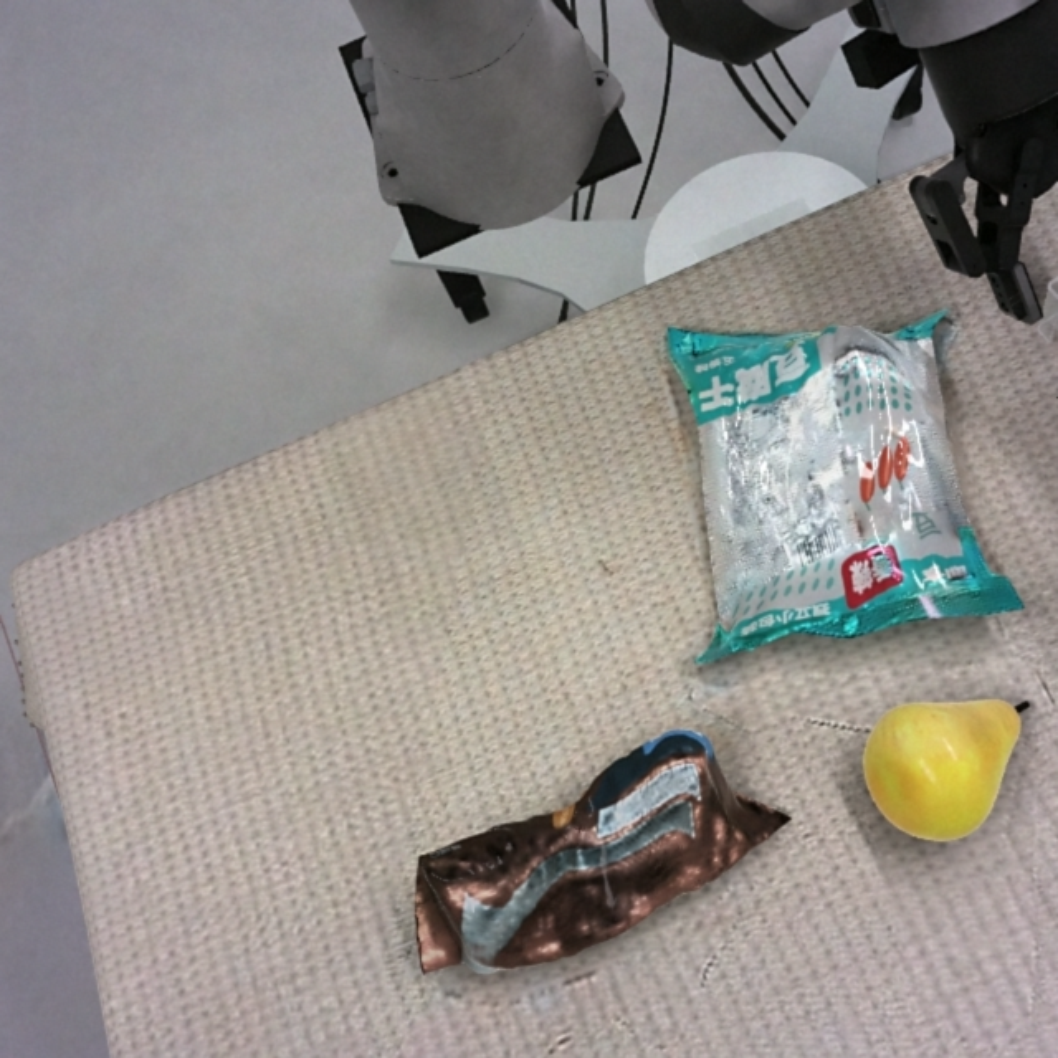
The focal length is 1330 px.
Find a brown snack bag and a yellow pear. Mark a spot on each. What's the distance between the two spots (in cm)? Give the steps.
Brown snack bag: pixel (526, 878), depth: about 70.9 cm
Yellow pear: pixel (953, 772), depth: about 67.4 cm
Difference in the image plane: about 22.5 cm
Depth difference = 70.9 - 67.4 = 3.5 cm
Total distance = sqrt(difference in the image plane^2 + depth difference^2) = sqrt(22.5^2 + 3.5^2) = 22.8 cm
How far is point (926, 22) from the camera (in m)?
0.647
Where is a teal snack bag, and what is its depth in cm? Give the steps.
Position in the image: (786, 422)
Opposite edges: (834, 326), (859, 636)
Size in the image = sqrt((859 - 834)^2 + (636 - 326)^2) = 311 px
Actual size: about 19.0 cm
Depth = focal length * actual size / size in the image = 1330 * 19.0 / 311 = 81.3 cm
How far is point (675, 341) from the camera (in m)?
0.858
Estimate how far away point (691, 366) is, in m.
0.837
